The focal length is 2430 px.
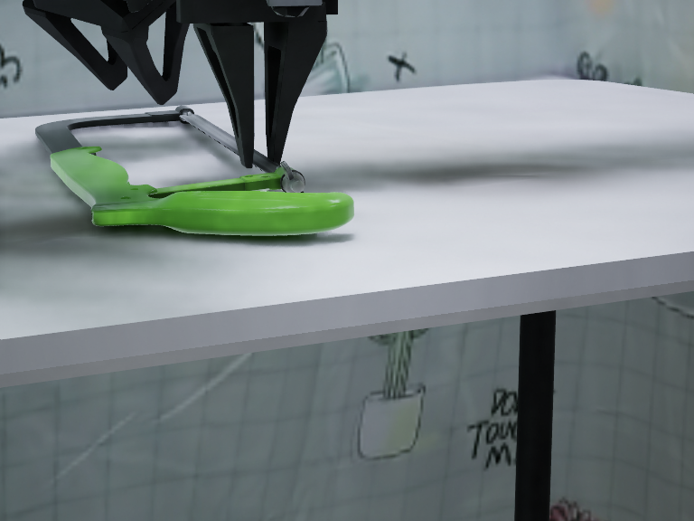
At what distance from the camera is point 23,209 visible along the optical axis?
1.144 meters

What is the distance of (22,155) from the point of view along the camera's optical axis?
1.333 m

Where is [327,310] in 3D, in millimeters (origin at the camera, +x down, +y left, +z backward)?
(19, 7, -929)

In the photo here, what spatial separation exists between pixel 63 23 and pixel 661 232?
42.2 centimetres

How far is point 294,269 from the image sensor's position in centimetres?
98.6

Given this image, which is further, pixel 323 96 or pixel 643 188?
pixel 323 96

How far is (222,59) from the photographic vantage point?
1.173m

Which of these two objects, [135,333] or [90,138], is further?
[90,138]

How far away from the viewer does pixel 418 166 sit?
1.285m

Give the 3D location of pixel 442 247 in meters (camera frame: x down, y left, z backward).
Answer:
(-0.006, -0.041, -1.039)

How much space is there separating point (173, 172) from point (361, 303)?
0.348 meters

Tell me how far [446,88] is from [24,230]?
63.2cm

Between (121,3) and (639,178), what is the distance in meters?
0.294

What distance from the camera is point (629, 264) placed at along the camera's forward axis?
3.314 feet

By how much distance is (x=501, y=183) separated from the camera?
1226mm

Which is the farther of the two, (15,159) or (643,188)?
(15,159)

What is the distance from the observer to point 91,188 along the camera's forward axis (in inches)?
44.81
